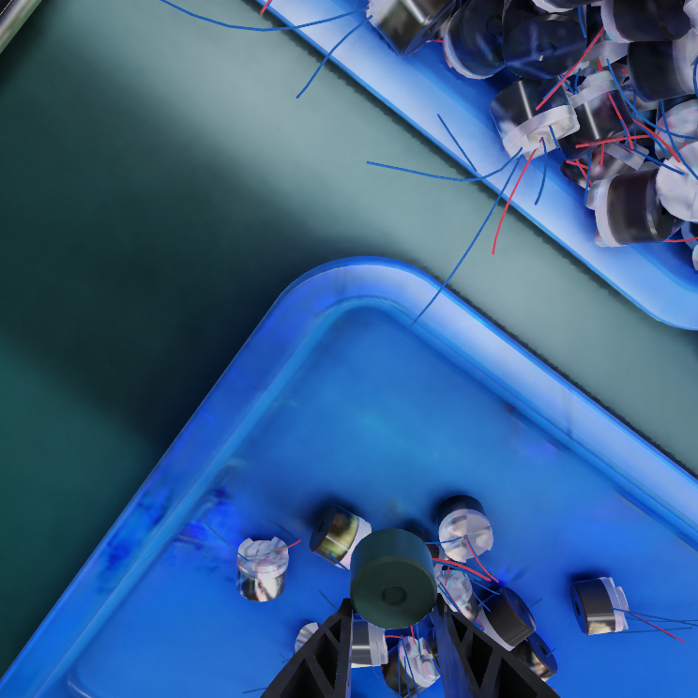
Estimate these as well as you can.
(1) How far does the hand need to go straight ahead to be even with the small capped cylinder @ (255, 569)? Round it.
Solution: 7 centimeters
(2) How far is the small capped cylinder @ (255, 569) displaced sideways from the gripper fingers? Round it.
Solution: Left by 5 centimeters
